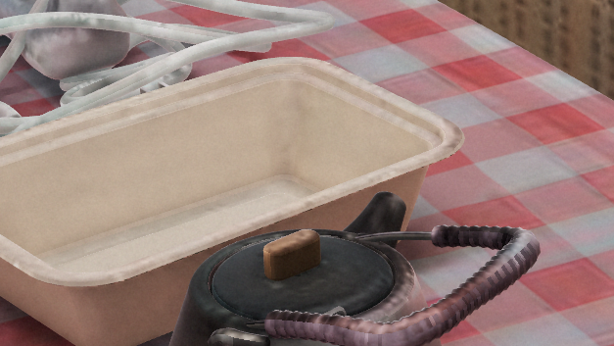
depth of the point at [603, 238]: 1053 mm
camera-to-point at [479, 151] distance: 1127 mm
depth reading for the point at [574, 187]: 1094 mm
farther one between the point at [154, 53] and the point at [582, 270]: The point at [154, 53]
viewer distance to the point at [346, 258]: 911 mm
the point at [603, 238] ↔ the point at [346, 258] distance: 175 mm
